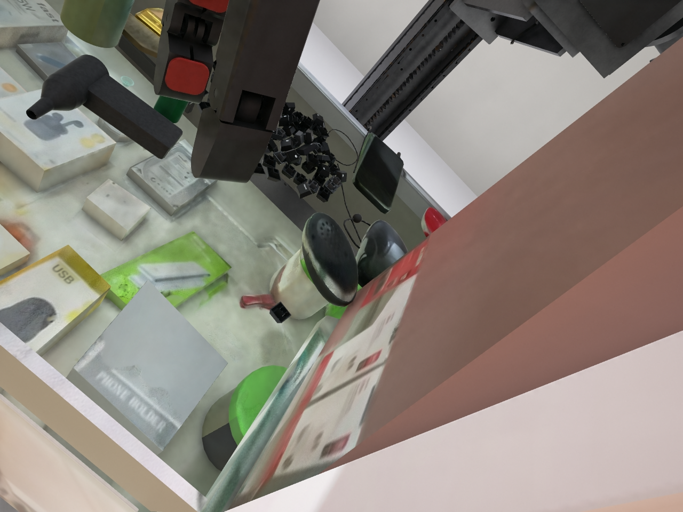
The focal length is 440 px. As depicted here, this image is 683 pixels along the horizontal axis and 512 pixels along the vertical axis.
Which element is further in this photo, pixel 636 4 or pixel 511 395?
pixel 636 4

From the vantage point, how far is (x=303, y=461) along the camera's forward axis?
0.280 metres

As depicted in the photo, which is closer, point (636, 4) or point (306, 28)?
point (306, 28)

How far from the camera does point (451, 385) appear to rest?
0.218m

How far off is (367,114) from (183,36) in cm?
88.5

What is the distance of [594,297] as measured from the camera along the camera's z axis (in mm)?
190

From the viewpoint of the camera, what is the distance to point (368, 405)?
0.267 metres

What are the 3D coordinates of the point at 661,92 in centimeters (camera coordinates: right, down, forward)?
(19.9, -10.2, 27.6)

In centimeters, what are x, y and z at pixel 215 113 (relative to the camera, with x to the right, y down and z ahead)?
(-8.2, -9.3, 28.9)

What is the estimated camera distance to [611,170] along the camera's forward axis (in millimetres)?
251

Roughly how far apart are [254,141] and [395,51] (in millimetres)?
888

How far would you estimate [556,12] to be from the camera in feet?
2.434

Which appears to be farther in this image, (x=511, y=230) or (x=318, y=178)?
(x=318, y=178)

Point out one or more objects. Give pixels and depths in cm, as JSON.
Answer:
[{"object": "black smartphone", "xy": [382, 179], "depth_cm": 72.6}, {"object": "black electric blower", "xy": [92, 78], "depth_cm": 42.0}]

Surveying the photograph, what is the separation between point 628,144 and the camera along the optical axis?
259 millimetres

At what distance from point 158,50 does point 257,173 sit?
0.588 ft

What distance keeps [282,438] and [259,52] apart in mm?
277

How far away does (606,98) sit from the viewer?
1.137ft
